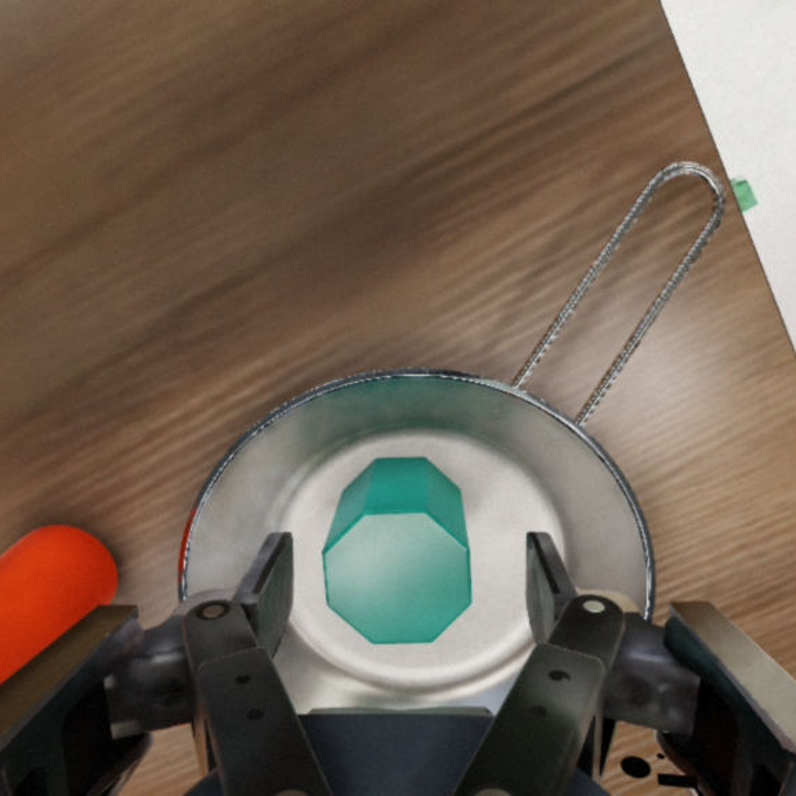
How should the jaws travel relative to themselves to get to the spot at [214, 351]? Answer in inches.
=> 2.3 to the left, 2.2 up, 0.8 forward
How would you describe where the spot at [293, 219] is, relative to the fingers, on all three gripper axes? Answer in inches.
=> 1.3 to the left, 3.7 up, 0.8 forward
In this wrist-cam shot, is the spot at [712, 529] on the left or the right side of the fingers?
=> right
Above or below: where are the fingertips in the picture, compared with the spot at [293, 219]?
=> below
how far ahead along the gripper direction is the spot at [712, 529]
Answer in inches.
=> 0.9
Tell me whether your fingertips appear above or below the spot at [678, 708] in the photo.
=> above
